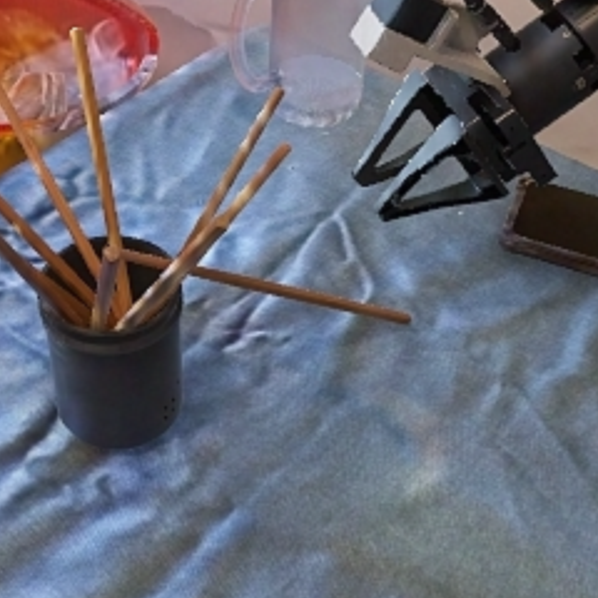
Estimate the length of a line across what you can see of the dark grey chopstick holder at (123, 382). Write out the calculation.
Real size ~ 7.3 cm
Edge pixels: (52, 376), (181, 364)
Size in pixels = sqrt((181 - 52)**2 + (376 - 364)**2) = 130 px
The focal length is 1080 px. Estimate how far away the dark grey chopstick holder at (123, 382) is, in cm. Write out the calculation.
Depth = focal length * real size / size in pixels = 1080 * 7.3 / 130 = 60.6 cm
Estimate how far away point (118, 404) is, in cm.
61.0
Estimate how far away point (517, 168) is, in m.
0.625
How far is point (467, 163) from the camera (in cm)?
64.8
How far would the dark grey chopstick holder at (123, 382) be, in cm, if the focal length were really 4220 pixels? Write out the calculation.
Depth = focal length * real size / size in pixels = 4220 * 7.3 / 130 = 237.0 cm
